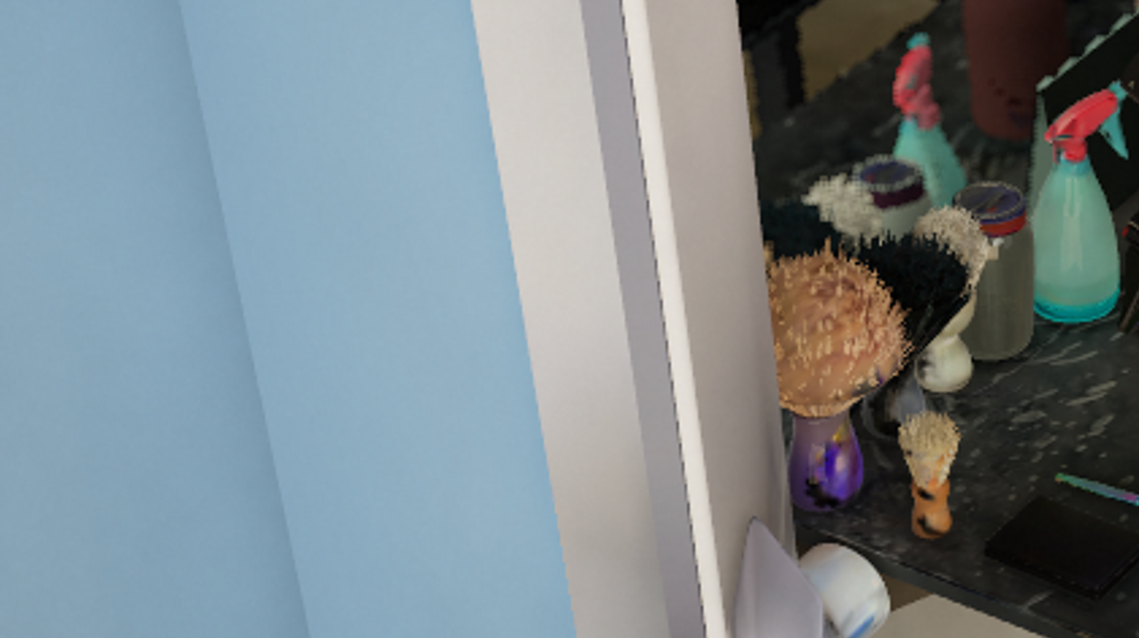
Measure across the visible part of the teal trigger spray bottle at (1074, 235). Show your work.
Real span ≈ 14.5 cm
Edge pixels: (1072, 165), (1077, 321)
Span in the image = √((1077 − 1072)² + (321 − 165)²) = 156 px
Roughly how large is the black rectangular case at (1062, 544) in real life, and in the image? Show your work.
Real span ≈ 10.9 cm
Edge pixels: (1006, 521), (1130, 572)
Span in the image = √((1130 − 1006)² + (572 − 521)²) = 134 px
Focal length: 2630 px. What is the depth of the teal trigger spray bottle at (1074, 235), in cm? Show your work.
Distance = focal length × real span ÷ span in the image = 2630 × 14.5 ÷ 156 = 244.5 cm
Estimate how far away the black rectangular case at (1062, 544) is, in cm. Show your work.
Distance = focal length × real span ÷ span in the image = 2630 × 10.9 ÷ 134 = 213.9 cm
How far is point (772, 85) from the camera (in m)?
2.042
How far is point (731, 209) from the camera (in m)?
1.789
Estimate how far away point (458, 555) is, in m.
2.311
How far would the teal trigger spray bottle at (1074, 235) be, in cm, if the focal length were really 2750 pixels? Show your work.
Distance = focal length × real span ÷ span in the image = 2750 × 14.5 ÷ 156 = 255.6 cm
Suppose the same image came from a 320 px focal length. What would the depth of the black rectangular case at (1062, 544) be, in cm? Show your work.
Distance = focal length × real span ÷ span in the image = 320 × 10.9 ÷ 134 = 26.0 cm
